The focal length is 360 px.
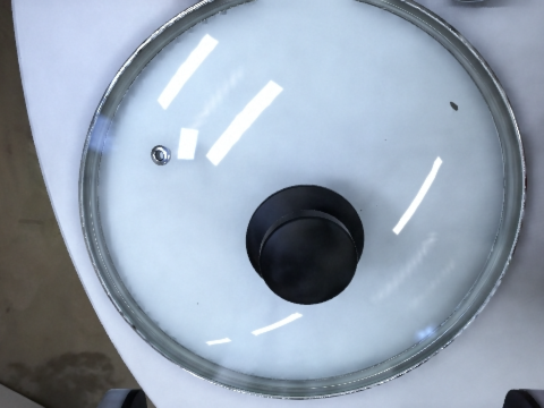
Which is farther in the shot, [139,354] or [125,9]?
[139,354]

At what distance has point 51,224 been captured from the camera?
1013 mm

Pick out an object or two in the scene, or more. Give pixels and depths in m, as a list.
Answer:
- glass lid (209, 160): 0.175 m

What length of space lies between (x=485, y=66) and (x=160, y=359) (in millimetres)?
261

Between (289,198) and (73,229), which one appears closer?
(289,198)

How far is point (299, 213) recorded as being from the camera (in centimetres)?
15.9

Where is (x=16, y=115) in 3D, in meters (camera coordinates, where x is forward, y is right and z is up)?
(0.921, -0.641, 0.223)

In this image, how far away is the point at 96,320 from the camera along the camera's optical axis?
3.638 ft

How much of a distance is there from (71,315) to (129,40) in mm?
1144

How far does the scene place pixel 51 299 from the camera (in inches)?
42.86

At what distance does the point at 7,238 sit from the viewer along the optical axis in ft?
3.374

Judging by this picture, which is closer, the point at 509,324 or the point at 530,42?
the point at 530,42

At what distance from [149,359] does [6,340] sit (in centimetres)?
120.1

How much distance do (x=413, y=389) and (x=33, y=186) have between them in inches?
41.35

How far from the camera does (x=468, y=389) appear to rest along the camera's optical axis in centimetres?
25.2

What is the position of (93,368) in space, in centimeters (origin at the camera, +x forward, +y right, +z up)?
(116.7, -57.0, -52.9)

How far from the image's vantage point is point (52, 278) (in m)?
1.066

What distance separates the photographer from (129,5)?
0.589 ft
